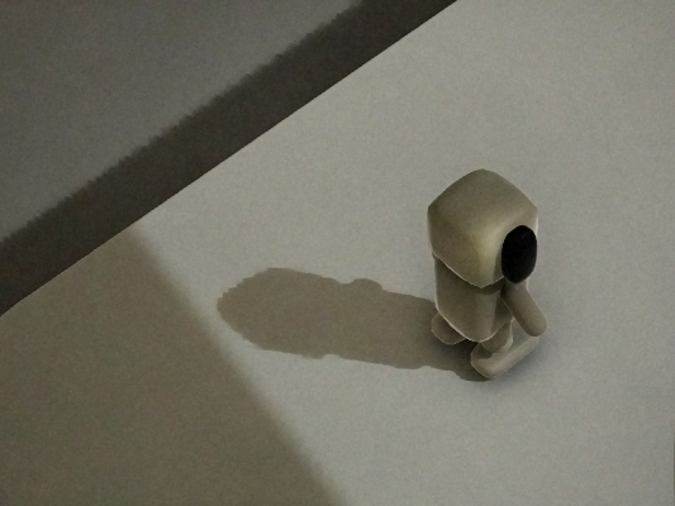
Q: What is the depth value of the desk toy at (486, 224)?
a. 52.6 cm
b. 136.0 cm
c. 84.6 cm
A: a.
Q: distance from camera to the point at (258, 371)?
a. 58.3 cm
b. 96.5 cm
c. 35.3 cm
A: a.
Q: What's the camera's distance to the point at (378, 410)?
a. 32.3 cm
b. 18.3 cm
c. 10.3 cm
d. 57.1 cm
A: d.
